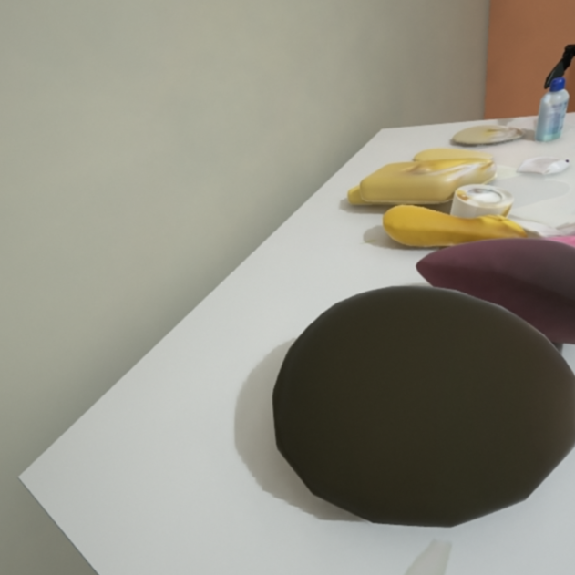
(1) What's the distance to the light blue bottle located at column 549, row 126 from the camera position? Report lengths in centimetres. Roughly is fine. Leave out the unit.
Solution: 77
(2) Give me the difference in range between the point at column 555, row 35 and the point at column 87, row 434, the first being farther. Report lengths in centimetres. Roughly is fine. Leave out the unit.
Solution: 135
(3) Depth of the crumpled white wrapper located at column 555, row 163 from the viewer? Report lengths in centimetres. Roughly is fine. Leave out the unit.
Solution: 69
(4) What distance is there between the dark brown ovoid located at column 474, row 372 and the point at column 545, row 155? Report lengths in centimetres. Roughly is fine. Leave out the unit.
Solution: 67
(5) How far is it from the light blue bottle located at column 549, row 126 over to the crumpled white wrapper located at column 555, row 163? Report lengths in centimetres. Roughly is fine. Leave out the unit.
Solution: 13
